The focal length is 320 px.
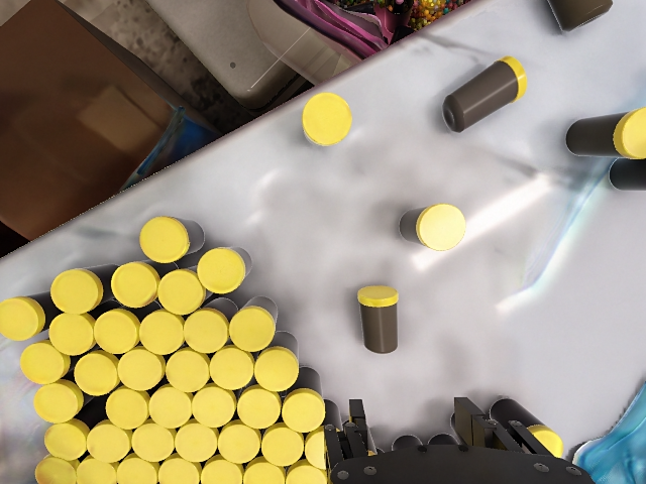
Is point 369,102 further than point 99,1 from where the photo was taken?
No

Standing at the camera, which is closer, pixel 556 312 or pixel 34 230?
pixel 556 312

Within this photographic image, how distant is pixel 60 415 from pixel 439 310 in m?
0.31

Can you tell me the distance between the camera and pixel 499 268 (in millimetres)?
267

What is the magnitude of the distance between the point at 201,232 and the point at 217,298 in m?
0.06

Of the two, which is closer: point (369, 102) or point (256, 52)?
point (369, 102)

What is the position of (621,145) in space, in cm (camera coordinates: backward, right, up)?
(-20.3, 19.2, 6.2)

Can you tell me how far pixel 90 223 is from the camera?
0.26 m

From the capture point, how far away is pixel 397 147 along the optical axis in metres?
0.25

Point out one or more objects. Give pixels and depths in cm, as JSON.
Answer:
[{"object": "capped tube", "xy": [373, 310], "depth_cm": 24.3}]

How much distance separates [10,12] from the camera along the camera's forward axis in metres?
0.91

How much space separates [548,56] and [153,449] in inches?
16.60

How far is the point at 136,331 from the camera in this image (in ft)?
0.74

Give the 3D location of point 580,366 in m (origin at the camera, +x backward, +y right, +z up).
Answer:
(-0.280, 0.229, -0.111)

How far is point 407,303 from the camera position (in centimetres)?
27.2

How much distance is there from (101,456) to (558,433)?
389 millimetres

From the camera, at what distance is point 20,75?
2.064 feet

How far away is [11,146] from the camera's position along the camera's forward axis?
639 millimetres
